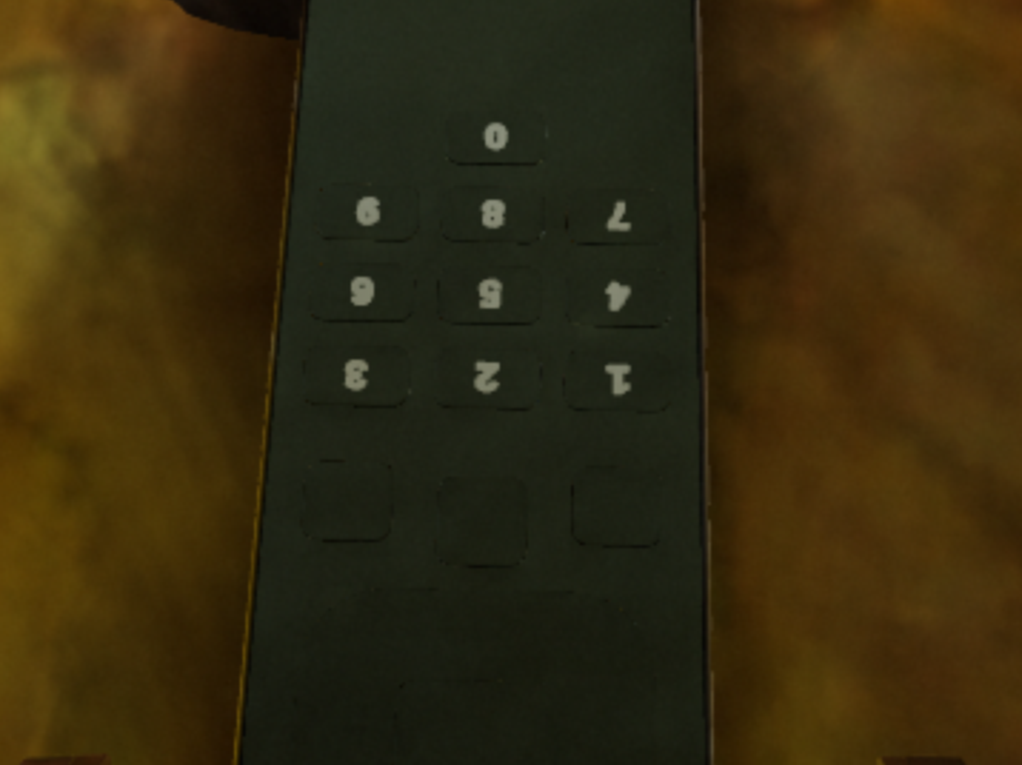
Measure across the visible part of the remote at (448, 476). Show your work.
True span ≈ 4.5 cm
Endpoints: (259, 476), (707, 476)
Apparent span = 707 − 259 = 448 px
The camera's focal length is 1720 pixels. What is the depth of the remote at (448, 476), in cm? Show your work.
Depth = focal length × true span / apparent span = 1720 × 4.5 / 448 = 17.3 cm
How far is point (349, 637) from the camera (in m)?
0.16
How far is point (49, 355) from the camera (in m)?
0.21
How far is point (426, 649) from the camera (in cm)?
16.4
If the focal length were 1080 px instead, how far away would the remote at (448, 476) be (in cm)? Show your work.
Depth = focal length × true span / apparent span = 1080 × 4.5 / 448 = 10.8 cm
